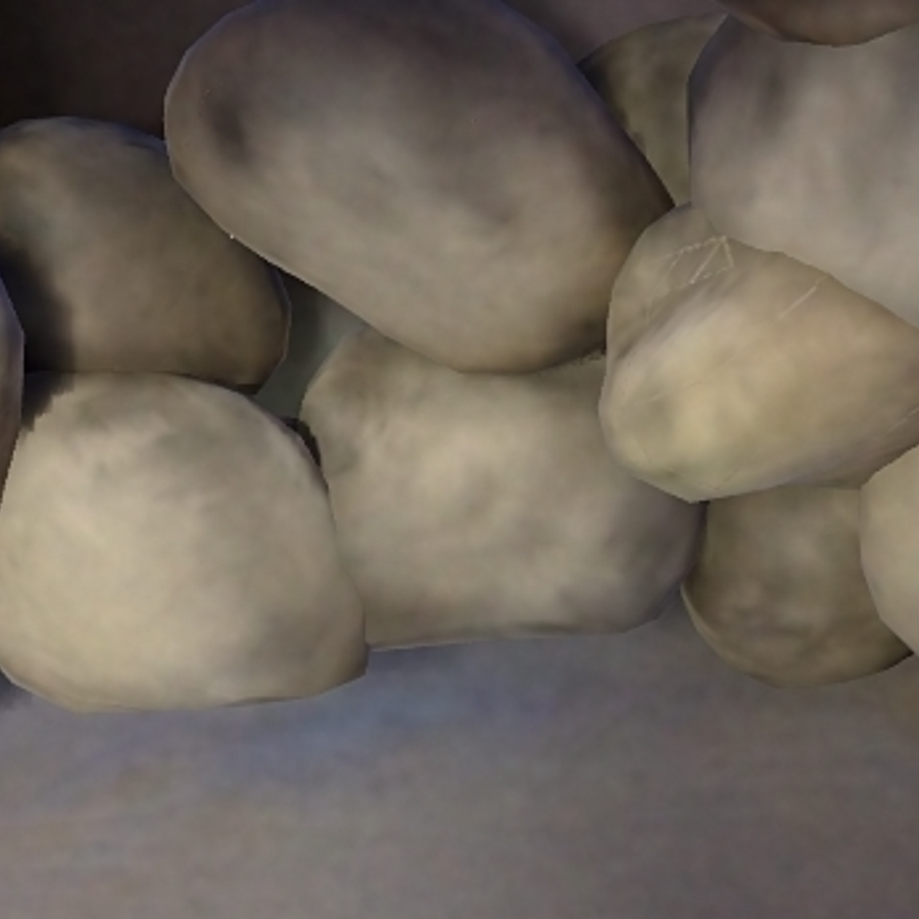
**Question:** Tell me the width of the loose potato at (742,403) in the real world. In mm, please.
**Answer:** Just about 39 millimetres.

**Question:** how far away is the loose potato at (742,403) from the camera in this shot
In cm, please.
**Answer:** 27.0 centimetres from the camera.

